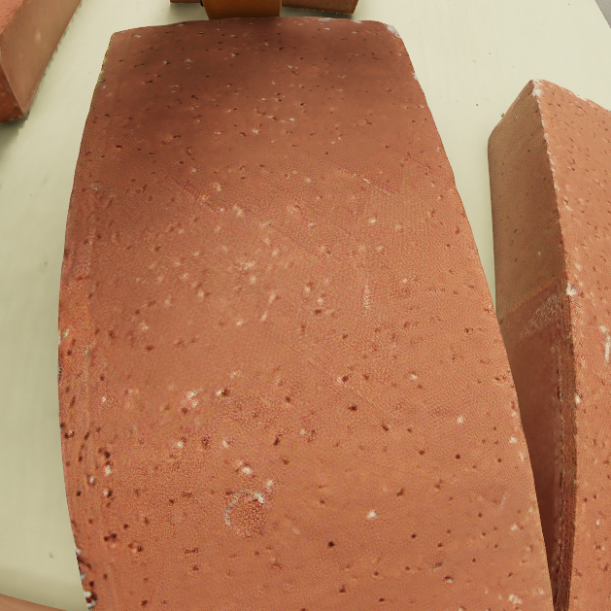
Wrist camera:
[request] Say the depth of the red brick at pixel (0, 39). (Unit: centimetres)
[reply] 15.5 cm
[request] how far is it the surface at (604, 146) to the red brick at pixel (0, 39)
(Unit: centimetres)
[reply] 28.0 cm
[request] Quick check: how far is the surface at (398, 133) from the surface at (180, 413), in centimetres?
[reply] 11.0 cm
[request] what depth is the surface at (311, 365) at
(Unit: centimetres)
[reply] 10.8 cm
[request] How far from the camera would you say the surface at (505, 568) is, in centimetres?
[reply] 9.1 cm
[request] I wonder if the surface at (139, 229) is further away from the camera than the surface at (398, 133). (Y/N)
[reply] N
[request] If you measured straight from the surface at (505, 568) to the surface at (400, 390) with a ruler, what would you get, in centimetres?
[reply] 5.5 cm
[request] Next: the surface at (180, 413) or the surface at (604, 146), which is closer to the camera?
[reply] The surface at (180, 413)
